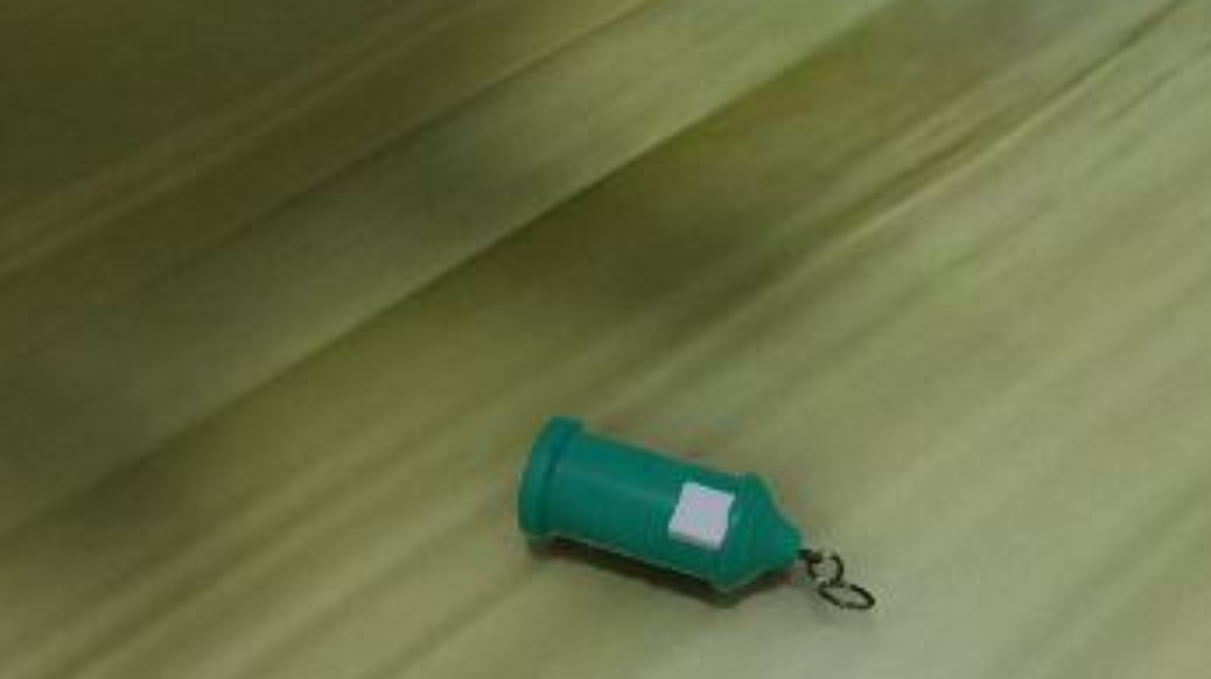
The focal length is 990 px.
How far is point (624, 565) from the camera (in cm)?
15.4
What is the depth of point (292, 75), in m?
0.197
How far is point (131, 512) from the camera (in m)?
0.157
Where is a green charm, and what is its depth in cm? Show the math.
Location: (603, 512)
Opposite edges: (525, 469), (839, 558)
Span in the image = sqrt((839 - 525)^2 + (558 - 469)^2) = 326 px
True span ≈ 4.7 cm
Depth = focal length * true span / span in the image = 990 * 4.7 / 326 = 14.3 cm
